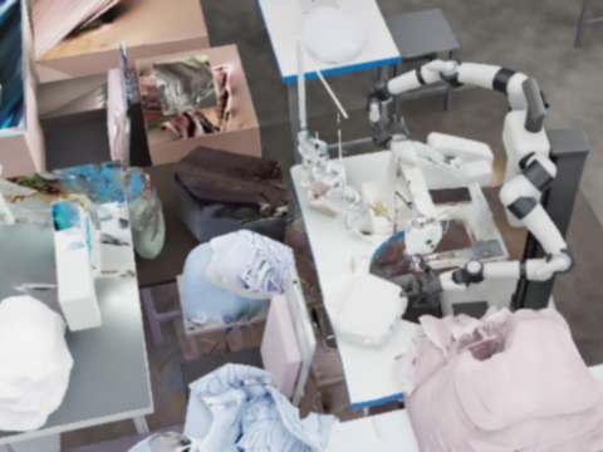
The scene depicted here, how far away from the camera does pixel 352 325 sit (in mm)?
3107

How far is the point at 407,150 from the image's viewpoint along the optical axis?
11.141ft

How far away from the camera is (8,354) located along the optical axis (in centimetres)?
295.7

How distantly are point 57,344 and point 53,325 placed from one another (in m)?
0.065

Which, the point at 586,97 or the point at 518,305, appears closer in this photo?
the point at 518,305

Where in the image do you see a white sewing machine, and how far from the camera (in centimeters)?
(422, 171), 343.1 centimeters

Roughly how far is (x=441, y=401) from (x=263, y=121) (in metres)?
2.568

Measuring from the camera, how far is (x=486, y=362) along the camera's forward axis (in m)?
2.719

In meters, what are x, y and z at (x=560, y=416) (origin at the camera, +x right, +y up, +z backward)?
(0.744, -0.546, -2.629)

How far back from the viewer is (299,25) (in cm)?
432.0

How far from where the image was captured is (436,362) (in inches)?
114.36

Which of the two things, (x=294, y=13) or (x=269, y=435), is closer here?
(x=269, y=435)

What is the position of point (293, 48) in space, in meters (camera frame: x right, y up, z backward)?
(-0.037, 0.812, -4.212)

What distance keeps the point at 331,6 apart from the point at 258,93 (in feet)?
2.911

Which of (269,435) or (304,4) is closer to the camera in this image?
(269,435)

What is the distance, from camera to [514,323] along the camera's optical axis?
9.178ft

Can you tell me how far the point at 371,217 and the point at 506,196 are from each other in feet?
2.186

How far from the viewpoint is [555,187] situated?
3.142 meters
